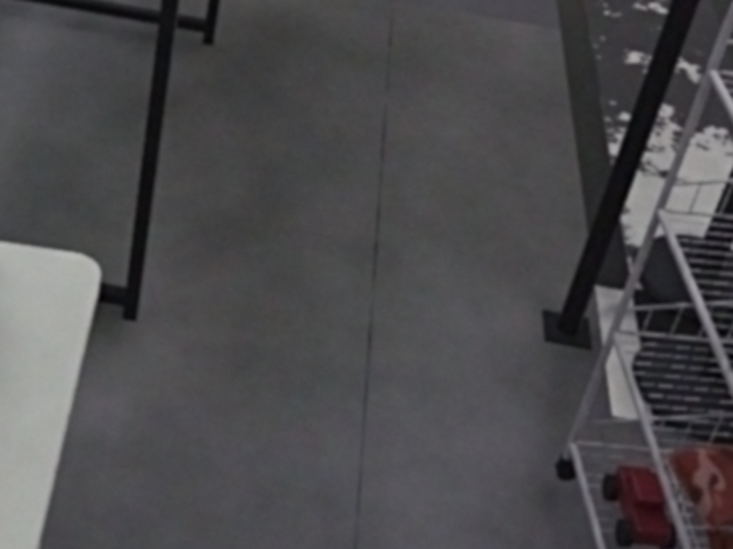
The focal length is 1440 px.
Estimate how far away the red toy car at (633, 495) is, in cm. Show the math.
Real span: about 14.8 cm
Endpoints: (625, 465), (648, 545)
Span in the image = sqrt((648 - 625)^2 + (545 - 465)^2) = 83 px
Depth = focal length * real span / span in the image = 1440 * 14.8 / 83 = 256.8 cm
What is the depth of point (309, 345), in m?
2.910
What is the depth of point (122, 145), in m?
3.419
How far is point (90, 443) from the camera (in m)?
2.620
